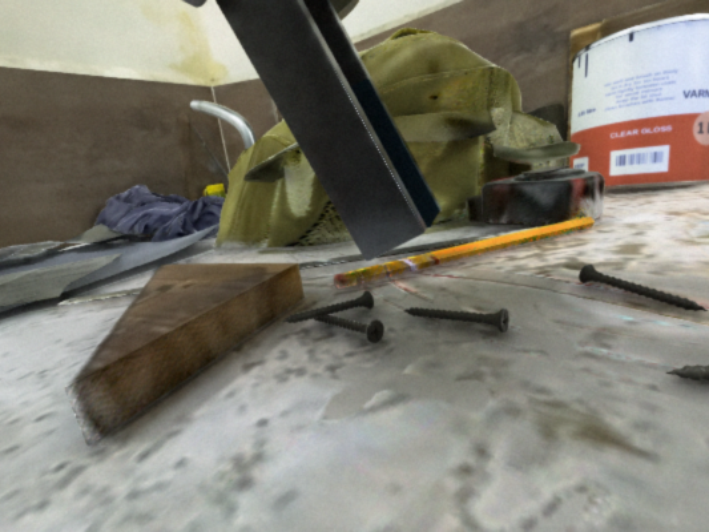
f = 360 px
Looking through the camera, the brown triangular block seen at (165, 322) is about 11.6 cm away.
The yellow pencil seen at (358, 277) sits 18.0 cm from the camera.
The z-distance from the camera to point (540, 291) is 14.6 cm.
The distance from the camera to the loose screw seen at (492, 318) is 11.8 cm.
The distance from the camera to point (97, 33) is 55.5 cm.
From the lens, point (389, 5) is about 56.3 cm away.
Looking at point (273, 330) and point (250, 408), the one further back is point (273, 330).
